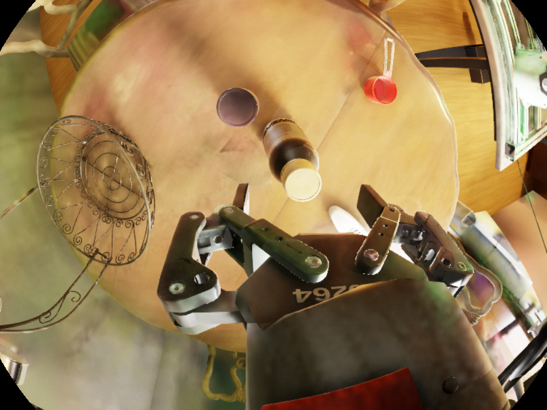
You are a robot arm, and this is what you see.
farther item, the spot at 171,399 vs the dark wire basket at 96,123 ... the spot at 171,399
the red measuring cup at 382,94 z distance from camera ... 0.323 m
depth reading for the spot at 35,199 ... 0.692 m
